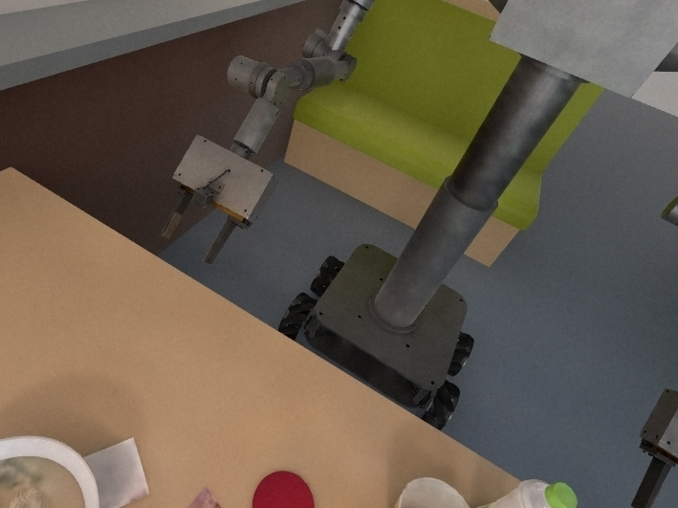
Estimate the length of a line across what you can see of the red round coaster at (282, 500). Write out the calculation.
Real size ≈ 9.2 cm
Opposite edges: (252, 507), (314, 507)
Size in pixels = 314 − 252 = 62 px
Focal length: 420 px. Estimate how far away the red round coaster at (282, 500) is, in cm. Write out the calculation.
Distance from the camera = focal length × real size / size in pixels = 420 × 9.2 / 62 = 62.3 cm
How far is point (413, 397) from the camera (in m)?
1.45
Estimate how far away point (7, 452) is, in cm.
51.4
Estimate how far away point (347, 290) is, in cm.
154.1
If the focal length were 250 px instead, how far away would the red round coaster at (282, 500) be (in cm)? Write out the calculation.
Distance from the camera = focal length × real size / size in pixels = 250 × 9.2 / 62 = 37.1 cm
